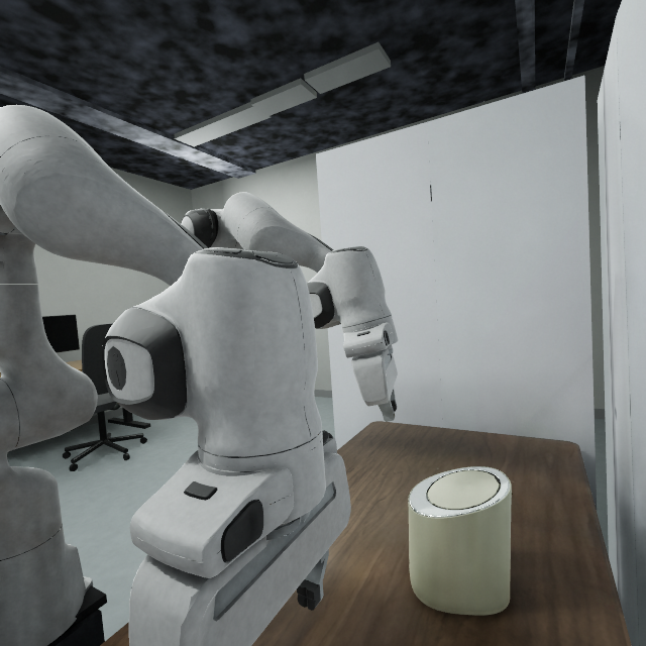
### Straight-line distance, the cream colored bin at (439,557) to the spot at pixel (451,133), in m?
Approximately 1.093 metres

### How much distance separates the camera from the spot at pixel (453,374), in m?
Approximately 1.171 metres

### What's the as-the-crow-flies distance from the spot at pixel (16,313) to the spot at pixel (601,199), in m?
Approximately 1.381 metres

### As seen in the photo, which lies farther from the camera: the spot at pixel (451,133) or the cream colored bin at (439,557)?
The spot at pixel (451,133)

